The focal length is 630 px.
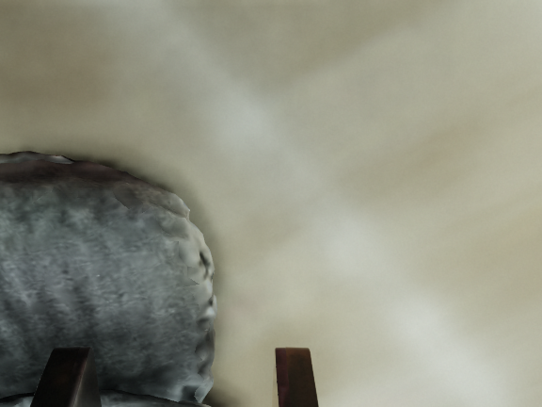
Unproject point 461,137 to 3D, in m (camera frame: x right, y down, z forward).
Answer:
(0.037, -0.013, 0.125)

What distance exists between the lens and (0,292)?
0.119m

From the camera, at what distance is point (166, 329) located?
130 mm

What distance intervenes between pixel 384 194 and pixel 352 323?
34mm

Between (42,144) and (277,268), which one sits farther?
(277,268)

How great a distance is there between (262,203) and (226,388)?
0.052 metres

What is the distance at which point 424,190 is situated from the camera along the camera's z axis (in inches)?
5.11

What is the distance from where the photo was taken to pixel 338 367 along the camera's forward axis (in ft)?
0.499

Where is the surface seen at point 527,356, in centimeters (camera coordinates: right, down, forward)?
(6.4, 3.8, 16.0)

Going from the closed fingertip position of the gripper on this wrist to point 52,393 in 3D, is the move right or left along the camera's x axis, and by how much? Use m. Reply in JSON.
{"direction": "left", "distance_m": 0.019}

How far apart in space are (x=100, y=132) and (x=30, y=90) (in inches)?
0.54

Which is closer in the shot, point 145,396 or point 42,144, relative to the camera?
point 42,144

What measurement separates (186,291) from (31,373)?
3.8cm

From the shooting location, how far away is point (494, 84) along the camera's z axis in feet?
0.393

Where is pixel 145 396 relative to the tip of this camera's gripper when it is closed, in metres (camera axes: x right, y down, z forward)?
(-0.011, 0.008, 0.017)

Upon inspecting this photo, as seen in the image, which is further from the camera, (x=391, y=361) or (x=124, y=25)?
(x=391, y=361)

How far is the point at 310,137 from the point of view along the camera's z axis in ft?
0.392

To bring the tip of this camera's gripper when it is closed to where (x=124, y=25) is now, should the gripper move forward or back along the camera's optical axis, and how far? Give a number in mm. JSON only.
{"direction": "back", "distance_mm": 19}

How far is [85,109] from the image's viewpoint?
0.110 metres

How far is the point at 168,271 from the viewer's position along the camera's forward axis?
0.123 meters

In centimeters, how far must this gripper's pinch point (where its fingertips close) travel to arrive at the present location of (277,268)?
3.0

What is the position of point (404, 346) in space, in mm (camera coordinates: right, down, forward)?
(32, 34, 152)

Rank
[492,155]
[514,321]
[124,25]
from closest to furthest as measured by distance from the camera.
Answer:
[124,25]
[492,155]
[514,321]

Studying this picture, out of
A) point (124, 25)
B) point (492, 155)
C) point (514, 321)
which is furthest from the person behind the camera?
point (514, 321)

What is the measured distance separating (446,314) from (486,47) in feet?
0.207

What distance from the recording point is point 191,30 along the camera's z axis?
10.6 centimetres
